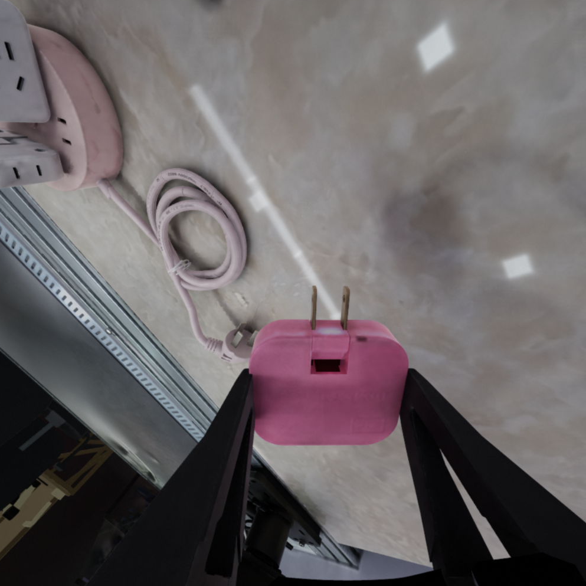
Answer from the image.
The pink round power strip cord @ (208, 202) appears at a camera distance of 187 mm.
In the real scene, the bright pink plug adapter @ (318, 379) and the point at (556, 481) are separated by 264 mm, point to point.
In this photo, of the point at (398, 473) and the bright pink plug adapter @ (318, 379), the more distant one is the point at (398, 473).
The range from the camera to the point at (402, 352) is 100 mm.
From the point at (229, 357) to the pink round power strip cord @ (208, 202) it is 134 mm.
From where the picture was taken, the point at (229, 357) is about 234 mm away.
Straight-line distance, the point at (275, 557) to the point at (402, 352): 469 mm.
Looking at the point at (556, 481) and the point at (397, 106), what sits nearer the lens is the point at (397, 106).
